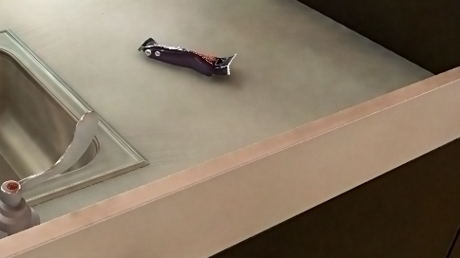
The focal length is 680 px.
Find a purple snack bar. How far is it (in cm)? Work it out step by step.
Pixel: (180, 54)
Endpoints: (137, 49), (228, 66)
Size in the image = √((228 - 137)² + (66 - 49)²) = 93 px
Physical size ≈ 13.4 cm
Distance from the camera = focal length × physical size / size in the image = 680 × 13.4 / 93 = 98.0 cm
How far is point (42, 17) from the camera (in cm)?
106.8
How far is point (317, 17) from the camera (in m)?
1.178
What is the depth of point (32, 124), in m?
0.936
